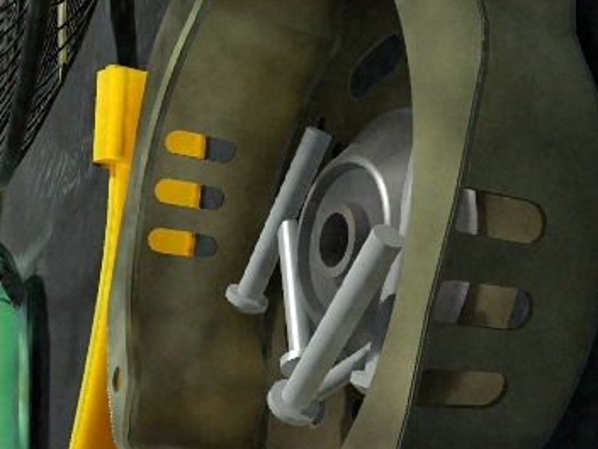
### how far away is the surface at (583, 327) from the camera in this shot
approximately 9.5 centimeters

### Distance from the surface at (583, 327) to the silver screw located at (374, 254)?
approximately 2.8 centimeters

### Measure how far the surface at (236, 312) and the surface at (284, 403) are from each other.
approximately 4.3 centimeters

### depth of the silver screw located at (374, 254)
approximately 10.9 centimeters

